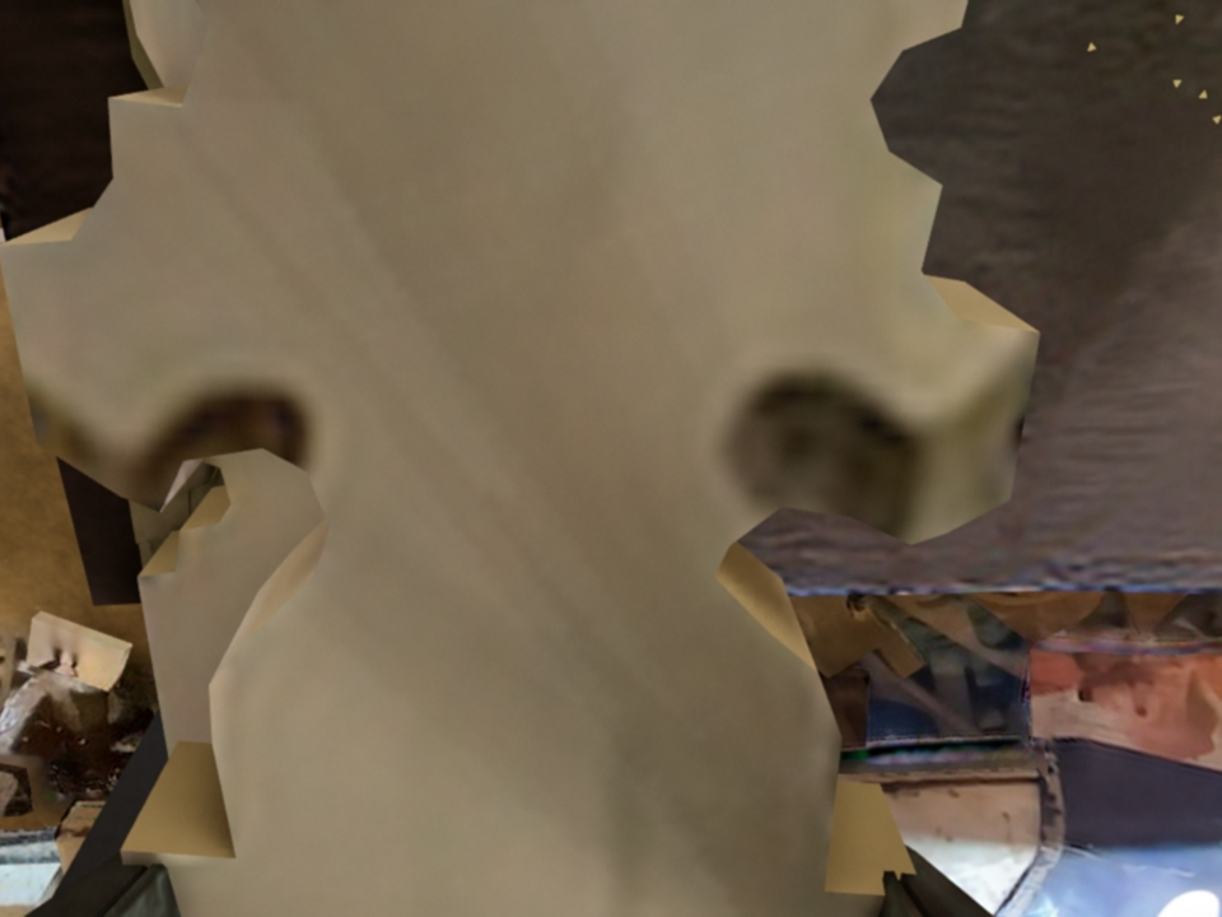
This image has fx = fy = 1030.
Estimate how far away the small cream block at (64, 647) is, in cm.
84.5
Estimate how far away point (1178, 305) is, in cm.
13.7
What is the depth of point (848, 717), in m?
0.91
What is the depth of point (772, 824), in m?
0.08
